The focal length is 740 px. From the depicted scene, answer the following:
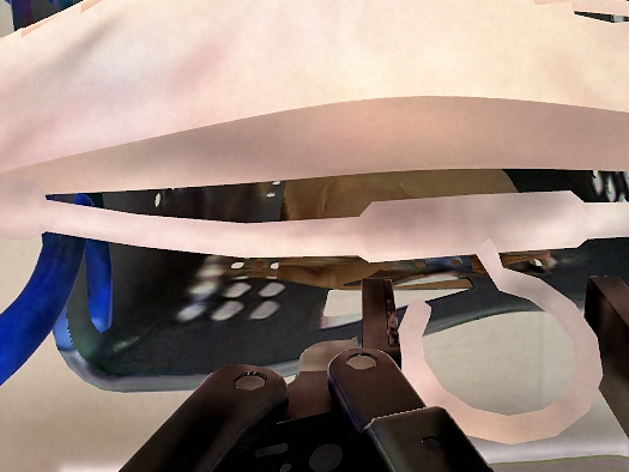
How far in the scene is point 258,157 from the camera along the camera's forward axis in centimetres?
19.1

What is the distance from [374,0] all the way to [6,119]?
102mm

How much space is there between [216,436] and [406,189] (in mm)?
636

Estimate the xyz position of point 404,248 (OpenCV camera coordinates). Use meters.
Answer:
(0.021, 0.003, 0.172)

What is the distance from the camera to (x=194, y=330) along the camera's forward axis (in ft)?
1.808

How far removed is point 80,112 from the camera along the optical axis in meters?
0.193

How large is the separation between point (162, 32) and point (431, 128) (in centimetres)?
7.4

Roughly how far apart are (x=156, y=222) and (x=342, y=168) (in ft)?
0.158

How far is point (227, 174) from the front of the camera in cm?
19.1

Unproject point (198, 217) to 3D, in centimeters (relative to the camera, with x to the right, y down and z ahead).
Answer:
(-11.5, -1.8, 73.5)

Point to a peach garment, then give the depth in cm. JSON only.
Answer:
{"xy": [128, 98], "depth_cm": 19.0}

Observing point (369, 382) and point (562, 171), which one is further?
point (562, 171)

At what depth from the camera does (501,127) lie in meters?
0.198

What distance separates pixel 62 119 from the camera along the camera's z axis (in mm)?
194

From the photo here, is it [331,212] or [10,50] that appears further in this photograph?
[331,212]

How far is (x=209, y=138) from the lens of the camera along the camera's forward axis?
0.641 ft

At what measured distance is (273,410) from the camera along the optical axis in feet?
0.378

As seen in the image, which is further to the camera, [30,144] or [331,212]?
[331,212]
